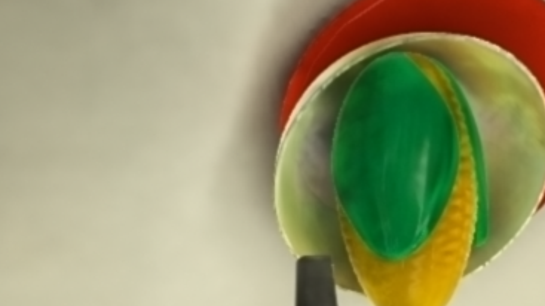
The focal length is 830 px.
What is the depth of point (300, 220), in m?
0.249
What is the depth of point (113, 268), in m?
0.281
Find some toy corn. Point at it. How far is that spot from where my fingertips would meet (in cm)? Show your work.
Where the fingertips would meet: at (446, 292), depth ≈ 17.0 cm
Toy corn: at (389, 149), depth ≈ 21.5 cm
Ahead = object depth - fingertip depth = 21.5 - 17.0 = 4.5 cm
Right of the fingertips ≈ -0.5 cm
Down from the fingertips ≈ -3.1 cm
Distance = √(ahead² + right² + down²) = √(4.5² + (-0.5)² + (-3.1)²) = 5.5 cm
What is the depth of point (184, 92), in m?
0.255
